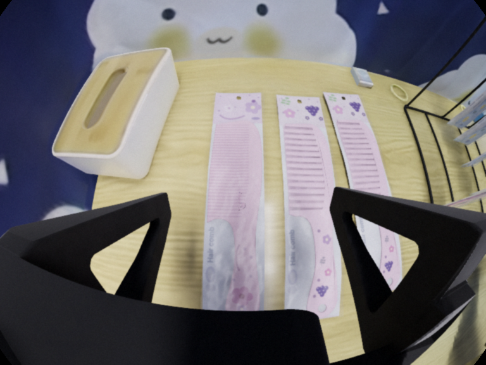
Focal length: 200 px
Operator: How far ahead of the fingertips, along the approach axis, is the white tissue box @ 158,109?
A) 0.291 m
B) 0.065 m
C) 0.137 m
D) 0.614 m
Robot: C
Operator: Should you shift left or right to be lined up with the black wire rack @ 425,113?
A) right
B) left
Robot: A
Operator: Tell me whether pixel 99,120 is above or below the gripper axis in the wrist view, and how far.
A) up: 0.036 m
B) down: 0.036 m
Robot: A
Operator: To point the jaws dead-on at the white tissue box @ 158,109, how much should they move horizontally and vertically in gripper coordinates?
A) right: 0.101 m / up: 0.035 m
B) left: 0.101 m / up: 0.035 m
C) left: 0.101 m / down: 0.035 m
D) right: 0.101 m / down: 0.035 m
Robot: B
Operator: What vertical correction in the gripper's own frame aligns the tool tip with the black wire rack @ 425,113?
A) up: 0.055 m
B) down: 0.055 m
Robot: A
